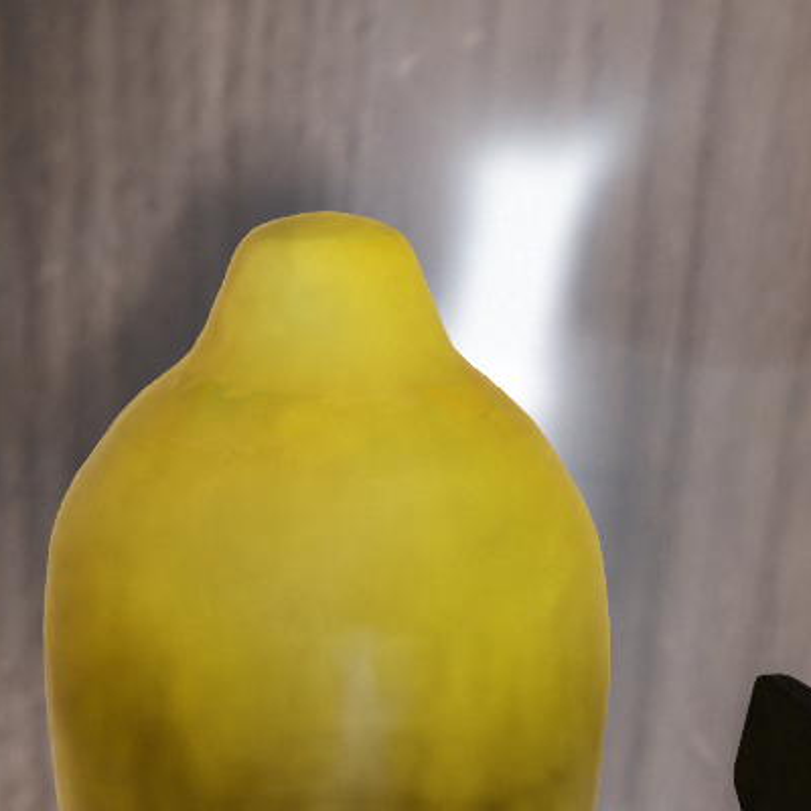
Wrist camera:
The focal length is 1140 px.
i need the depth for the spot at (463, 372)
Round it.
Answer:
The depth is 10 cm.
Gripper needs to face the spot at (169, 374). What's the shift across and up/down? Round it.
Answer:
Move the gripper 1 cm to the left and 3 cm up.
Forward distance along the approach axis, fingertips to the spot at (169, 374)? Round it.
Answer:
Approximately 1 cm.
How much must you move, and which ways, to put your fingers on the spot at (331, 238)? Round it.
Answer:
It's 0 cm to the right, 5 cm up and 1 cm forward.
